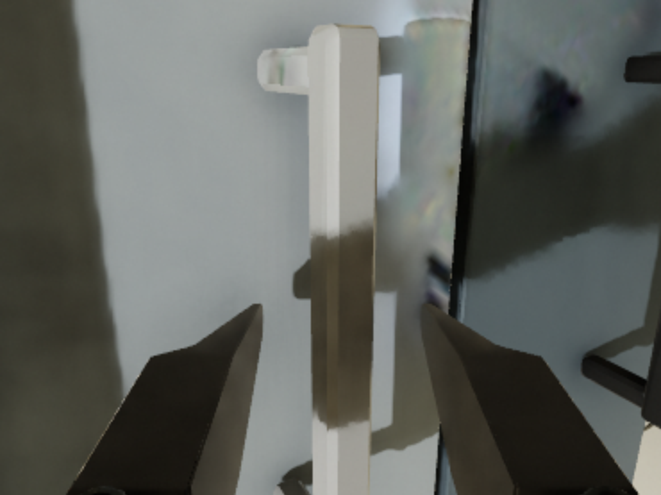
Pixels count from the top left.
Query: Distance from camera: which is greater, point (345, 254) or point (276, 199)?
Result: point (276, 199)
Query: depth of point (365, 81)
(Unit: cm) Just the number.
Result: 8.2
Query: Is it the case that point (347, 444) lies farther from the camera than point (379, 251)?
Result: nope
